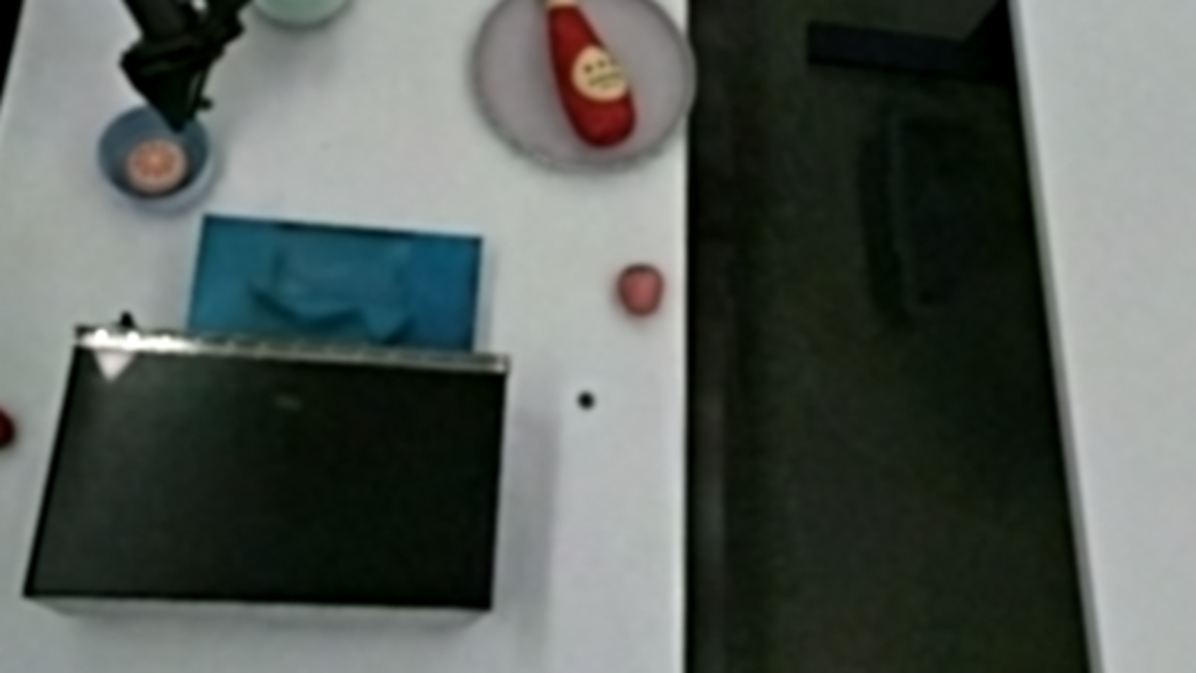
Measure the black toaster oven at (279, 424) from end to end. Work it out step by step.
True span ≈ 36.9 cm
Endpoints: (59, 408), (504, 442)
Span in the image = √((504 - 59)² + (442 - 408)²) = 446 px
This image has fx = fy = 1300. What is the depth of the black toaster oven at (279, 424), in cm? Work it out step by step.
Depth = focal length · true span / span in the image = 1300 · 36.9 / 446 = 107.6 cm
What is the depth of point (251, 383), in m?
1.119
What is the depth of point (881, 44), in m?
2.349
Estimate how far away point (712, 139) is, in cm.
222.4
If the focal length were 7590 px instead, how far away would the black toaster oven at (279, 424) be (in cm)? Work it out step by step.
Depth = focal length · true span / span in the image = 7590 · 36.9 / 446 = 628.0 cm
